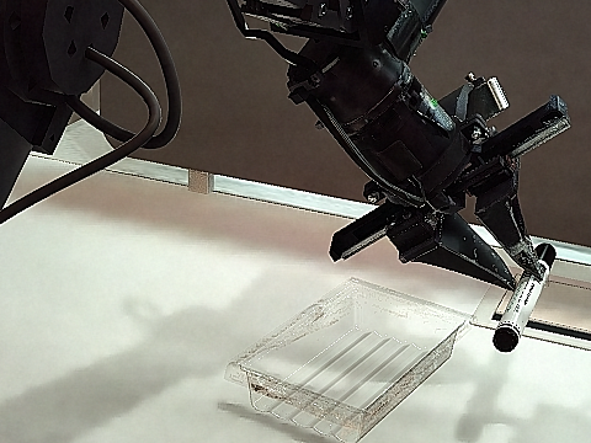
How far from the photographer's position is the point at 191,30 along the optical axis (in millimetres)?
1070

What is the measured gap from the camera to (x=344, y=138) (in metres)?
0.678

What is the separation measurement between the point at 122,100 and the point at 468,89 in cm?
43.6

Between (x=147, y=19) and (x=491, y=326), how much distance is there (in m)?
0.545

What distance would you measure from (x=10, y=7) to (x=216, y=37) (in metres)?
0.660

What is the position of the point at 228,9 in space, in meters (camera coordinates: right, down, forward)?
(-0.058, -0.183, 1.050)

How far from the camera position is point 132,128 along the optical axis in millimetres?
1129

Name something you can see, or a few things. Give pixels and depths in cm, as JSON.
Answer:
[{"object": "clear plastic box", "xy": [328, 374], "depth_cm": 82.0}, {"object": "whiteboard marker", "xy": [516, 325], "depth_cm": 70.3}]

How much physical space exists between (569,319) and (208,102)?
14.99 inches

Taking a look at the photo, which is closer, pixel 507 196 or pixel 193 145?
pixel 507 196

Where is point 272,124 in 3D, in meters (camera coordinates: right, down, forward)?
(-0.020, -0.085, 1.072)

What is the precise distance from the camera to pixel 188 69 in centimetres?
108.5

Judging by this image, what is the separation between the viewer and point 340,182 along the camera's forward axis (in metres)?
1.067

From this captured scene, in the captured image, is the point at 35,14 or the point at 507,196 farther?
the point at 507,196

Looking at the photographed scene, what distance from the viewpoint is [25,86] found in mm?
426

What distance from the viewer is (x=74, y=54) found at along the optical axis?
0.426 m

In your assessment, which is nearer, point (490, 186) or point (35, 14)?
point (35, 14)

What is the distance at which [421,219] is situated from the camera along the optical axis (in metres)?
0.734
